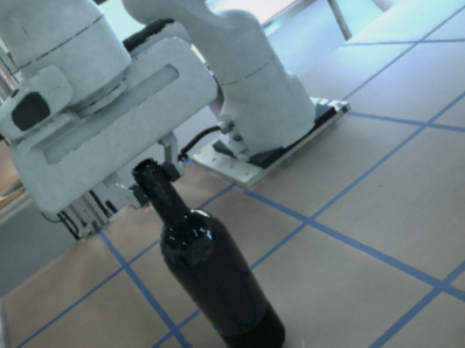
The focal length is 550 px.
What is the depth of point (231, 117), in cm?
96.4
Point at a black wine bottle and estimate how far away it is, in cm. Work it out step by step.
Location: (216, 269)
Opposite edges: (173, 276), (234, 240)
Size in pixels = √((234 - 173)² + (276 - 240)²) = 71 px
Real size ≈ 7.1 cm
Depth = focal length · real size / size in pixels = 550 · 7.1 / 71 = 55.0 cm
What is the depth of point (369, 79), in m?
1.065
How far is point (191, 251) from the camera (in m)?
0.522
